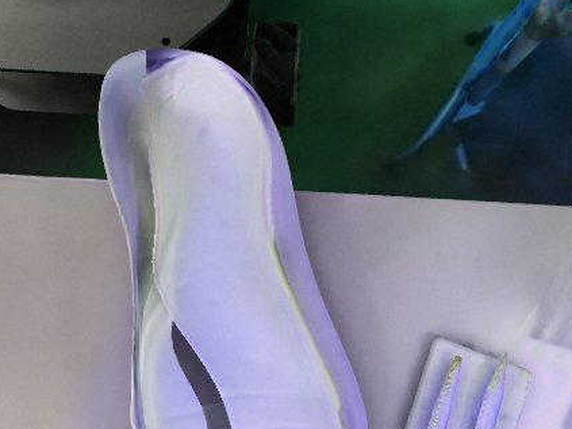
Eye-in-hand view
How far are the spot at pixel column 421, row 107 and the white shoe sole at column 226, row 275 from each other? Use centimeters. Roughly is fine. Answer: Somewhere around 86 cm.
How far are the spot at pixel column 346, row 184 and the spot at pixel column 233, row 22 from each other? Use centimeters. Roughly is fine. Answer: Somewhere around 37 cm.
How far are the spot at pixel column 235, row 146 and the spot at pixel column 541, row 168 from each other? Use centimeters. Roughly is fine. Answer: Somewhere around 92 cm.
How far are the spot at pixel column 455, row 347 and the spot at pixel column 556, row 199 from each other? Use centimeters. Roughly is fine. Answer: Somewhere around 84 cm.
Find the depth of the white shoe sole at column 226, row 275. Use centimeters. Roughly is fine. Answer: Around 20 cm.
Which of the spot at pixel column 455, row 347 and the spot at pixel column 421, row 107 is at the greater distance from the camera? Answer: The spot at pixel column 421, row 107 is more distant.
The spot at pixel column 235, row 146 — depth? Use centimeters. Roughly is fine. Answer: Somewhere near 21 cm.
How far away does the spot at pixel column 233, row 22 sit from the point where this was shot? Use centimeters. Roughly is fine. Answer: Looks like 81 cm.
